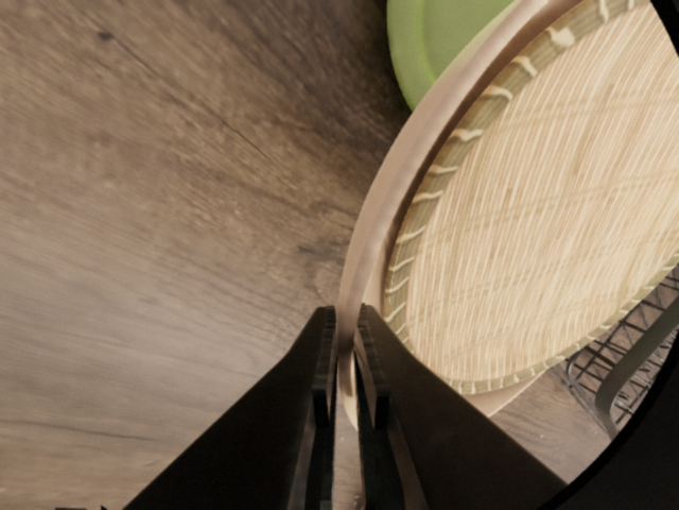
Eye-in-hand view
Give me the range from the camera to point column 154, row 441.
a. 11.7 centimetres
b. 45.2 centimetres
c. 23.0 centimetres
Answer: c. 23.0 centimetres
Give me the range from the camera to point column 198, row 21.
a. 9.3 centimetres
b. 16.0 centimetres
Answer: b. 16.0 centimetres
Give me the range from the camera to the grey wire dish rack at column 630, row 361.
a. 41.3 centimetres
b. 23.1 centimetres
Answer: b. 23.1 centimetres
